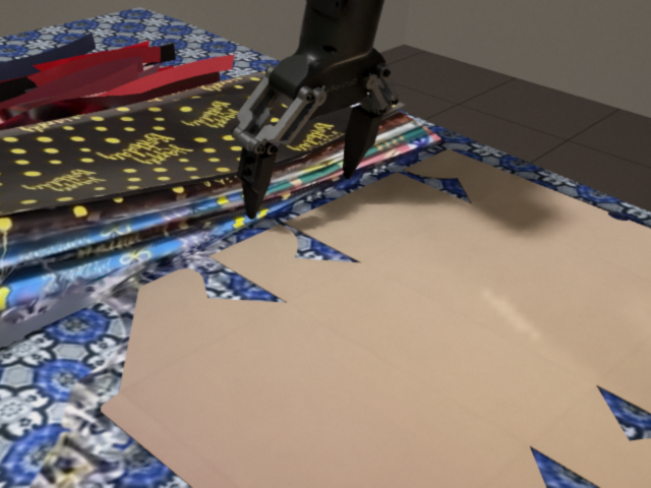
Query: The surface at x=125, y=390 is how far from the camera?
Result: Measured from the camera, the surface at x=125, y=390 is 464mm away.
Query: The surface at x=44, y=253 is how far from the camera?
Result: Measured from the camera, the surface at x=44, y=253 is 497mm away.
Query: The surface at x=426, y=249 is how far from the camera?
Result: Measured from the camera, the surface at x=426, y=249 is 616mm away.
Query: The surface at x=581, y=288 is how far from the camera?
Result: Measured from the camera, the surface at x=581, y=288 is 586mm away.
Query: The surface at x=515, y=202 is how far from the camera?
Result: Measured from the camera, the surface at x=515, y=202 is 689mm away.
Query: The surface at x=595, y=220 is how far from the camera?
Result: Measured from the camera, the surface at x=595, y=220 is 673mm away.
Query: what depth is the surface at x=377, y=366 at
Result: The z-distance from the camera to the surface at x=377, y=366 is 498mm.
